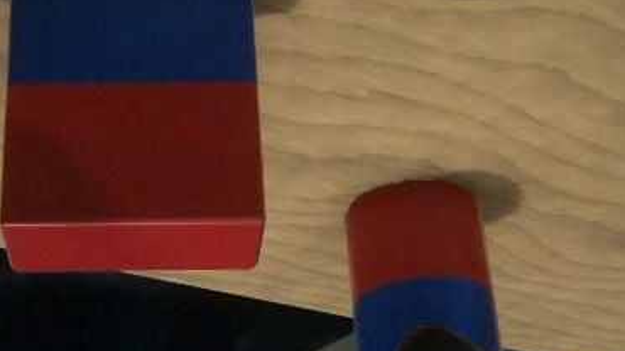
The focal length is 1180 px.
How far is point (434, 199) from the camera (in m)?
0.172
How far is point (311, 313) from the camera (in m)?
0.516
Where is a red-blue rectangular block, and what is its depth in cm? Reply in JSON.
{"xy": [183, 140], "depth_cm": 11.8}
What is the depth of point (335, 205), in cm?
18.2
